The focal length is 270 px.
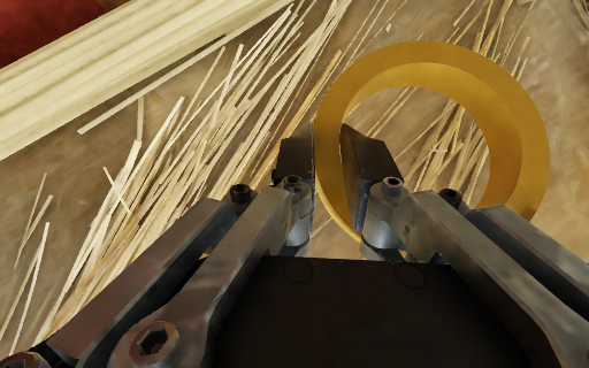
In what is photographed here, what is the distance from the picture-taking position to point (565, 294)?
0.041 metres

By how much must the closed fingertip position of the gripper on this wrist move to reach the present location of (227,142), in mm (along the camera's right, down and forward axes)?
(-69, -6, 85)

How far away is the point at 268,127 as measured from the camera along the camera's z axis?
227mm

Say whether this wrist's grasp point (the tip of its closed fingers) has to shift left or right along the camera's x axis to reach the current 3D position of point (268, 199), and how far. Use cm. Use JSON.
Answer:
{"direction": "left", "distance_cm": 2.0}

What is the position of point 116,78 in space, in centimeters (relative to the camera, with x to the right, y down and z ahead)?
(-13.8, -8.2, 21.2)

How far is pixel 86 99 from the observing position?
21.5 cm

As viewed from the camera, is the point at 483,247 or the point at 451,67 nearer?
the point at 483,247

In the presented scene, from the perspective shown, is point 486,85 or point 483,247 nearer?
point 483,247

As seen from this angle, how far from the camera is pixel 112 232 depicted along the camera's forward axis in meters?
0.215

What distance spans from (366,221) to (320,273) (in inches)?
1.25

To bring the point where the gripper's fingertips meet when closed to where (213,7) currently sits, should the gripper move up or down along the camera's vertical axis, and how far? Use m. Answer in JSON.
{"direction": "up", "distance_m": 0.108}

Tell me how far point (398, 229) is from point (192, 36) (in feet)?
0.741

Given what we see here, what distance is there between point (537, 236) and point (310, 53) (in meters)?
0.220

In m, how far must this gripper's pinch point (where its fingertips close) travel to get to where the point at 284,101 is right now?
0.107

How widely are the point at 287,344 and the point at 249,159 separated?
0.635ft

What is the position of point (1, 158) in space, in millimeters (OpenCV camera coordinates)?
(-235, -21, 220)

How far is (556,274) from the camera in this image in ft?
0.139

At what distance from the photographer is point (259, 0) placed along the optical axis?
0.732ft

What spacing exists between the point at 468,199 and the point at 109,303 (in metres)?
0.240

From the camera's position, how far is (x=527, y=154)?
118 mm

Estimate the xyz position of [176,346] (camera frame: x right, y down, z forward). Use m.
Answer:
(-0.013, 0.019, 0.031)

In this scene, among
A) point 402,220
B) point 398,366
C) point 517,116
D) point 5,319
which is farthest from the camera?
point 5,319

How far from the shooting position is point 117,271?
200mm

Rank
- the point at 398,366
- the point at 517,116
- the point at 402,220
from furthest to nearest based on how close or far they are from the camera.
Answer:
the point at 517,116 → the point at 402,220 → the point at 398,366

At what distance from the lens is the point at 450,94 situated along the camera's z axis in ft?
0.469

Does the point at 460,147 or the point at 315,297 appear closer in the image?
the point at 315,297

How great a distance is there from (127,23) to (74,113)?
8.6cm
